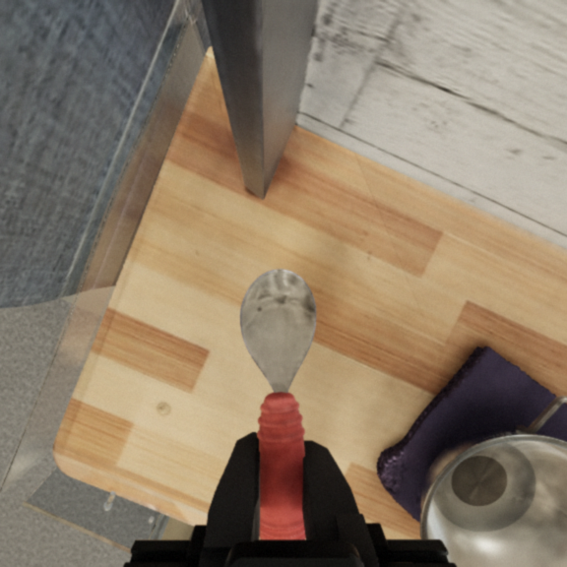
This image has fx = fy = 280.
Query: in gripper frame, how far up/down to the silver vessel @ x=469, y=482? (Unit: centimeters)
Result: Go 4.3 centimeters down.
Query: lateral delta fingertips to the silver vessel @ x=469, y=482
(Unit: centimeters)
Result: About 11.3 centimeters to the right, I think.
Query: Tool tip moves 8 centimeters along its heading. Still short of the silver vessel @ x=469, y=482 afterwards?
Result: no
